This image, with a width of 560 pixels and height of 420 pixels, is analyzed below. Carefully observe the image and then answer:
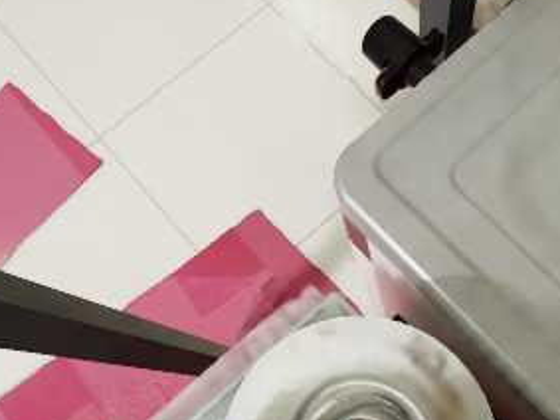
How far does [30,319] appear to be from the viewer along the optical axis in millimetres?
475

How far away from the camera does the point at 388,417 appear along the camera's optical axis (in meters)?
0.133

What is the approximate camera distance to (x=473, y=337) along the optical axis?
189 mm

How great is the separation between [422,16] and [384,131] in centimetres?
44.6

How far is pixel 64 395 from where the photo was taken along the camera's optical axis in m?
1.096

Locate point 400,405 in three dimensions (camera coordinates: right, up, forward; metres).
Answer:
(0.030, -0.048, 0.131)

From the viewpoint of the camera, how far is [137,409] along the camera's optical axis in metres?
1.056

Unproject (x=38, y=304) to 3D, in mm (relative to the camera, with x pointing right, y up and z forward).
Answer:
(-188, -78, 484)

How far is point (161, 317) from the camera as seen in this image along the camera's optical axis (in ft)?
3.631

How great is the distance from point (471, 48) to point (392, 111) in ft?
0.140

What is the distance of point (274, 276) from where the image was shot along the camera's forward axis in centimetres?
108.5

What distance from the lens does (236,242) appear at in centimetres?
112.6

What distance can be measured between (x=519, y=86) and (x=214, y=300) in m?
0.934

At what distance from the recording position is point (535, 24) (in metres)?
0.222

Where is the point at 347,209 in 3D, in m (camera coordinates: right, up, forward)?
(0.027, 0.000, 0.214)
